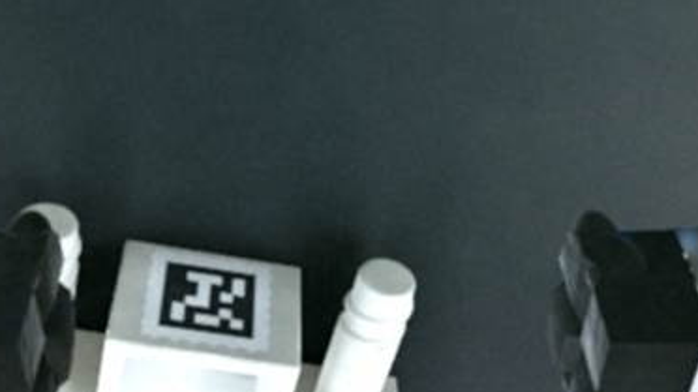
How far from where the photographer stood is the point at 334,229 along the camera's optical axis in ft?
0.77

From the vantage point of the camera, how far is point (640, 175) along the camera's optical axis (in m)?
0.23

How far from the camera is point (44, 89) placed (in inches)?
8.29

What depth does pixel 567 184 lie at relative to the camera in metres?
0.23

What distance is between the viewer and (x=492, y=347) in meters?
0.26

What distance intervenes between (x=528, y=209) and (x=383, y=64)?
0.161ft

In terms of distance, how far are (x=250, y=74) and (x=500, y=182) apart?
2.32 inches

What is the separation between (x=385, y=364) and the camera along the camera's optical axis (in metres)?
0.23

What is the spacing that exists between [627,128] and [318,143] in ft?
0.21

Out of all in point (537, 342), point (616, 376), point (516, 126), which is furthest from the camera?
point (537, 342)

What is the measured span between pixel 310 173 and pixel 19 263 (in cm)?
13.1

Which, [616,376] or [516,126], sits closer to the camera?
[616,376]

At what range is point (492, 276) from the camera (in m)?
0.24

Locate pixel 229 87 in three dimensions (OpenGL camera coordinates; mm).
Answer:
(-24, 22, -212)

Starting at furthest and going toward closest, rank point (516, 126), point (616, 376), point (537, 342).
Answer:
point (537, 342) → point (516, 126) → point (616, 376)

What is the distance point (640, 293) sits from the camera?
9.7 cm

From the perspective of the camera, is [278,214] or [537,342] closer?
[278,214]

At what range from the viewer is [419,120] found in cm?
21.8

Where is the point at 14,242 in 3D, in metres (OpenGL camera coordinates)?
(-0.031, -0.004, -0.099)

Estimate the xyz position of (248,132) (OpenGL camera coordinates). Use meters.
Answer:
(-0.021, 0.013, -0.219)

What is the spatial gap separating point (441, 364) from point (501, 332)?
17mm

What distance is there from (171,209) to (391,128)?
0.05 m

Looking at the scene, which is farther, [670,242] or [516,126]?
[516,126]
